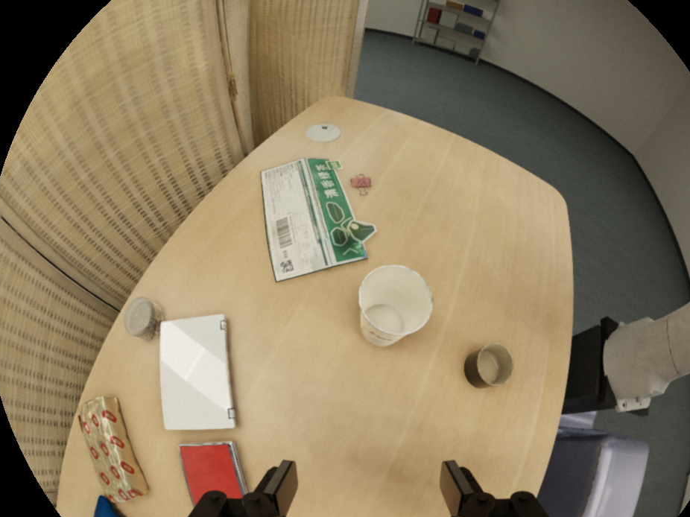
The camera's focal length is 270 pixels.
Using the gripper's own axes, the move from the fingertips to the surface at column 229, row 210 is 23.2 cm to the left, 26.2 cm up and 23.1 cm forward.
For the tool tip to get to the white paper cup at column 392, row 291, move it 2.7 cm to the right, 12.2 cm up and 16.8 cm forward.
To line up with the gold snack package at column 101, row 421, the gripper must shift left.
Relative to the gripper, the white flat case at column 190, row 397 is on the left.
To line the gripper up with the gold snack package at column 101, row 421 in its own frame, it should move 36.0 cm to the left and 6.4 cm down.
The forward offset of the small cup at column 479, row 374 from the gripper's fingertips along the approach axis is 15.1 cm.
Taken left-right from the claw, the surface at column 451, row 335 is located 11.1 cm to the right.
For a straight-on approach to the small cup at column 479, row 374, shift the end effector 13.0 cm to the right and 2.2 cm up.
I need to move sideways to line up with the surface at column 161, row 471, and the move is 27.1 cm to the left.
